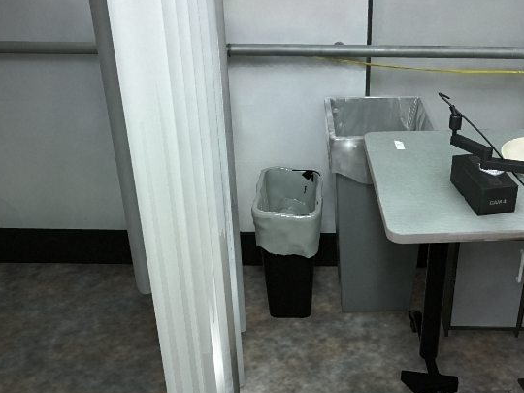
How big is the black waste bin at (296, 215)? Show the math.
Actual size ≈ 55.7 cm
Edge pixels: (279, 318), (289, 167)
Size in the image = √((289 - 279)² + (318 - 167)²) = 151 px
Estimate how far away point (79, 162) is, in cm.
272.8
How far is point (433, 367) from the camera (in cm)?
227.3
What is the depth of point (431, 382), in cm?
220.2
